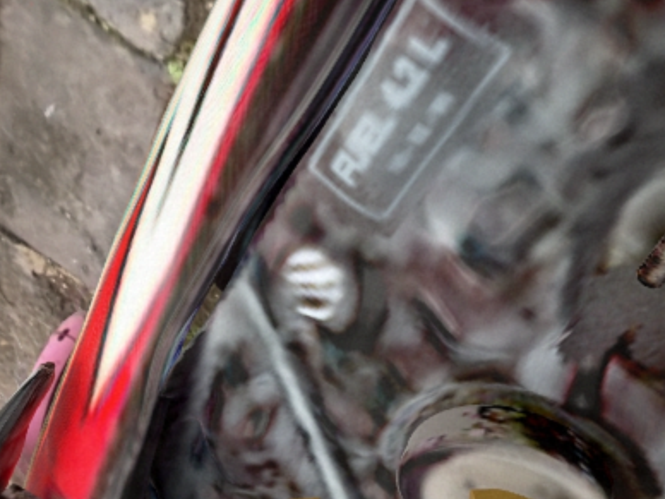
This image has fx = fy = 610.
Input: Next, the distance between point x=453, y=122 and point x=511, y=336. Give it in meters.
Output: 0.06 meters.
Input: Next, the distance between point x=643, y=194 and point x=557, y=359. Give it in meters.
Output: 0.05 meters.
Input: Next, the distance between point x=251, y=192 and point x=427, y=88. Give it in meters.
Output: 0.06 meters.
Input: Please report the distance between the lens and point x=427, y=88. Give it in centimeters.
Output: 13 centimeters.
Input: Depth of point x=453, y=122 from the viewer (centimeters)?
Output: 14 centimeters.
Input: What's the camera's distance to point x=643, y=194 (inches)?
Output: 5 inches.
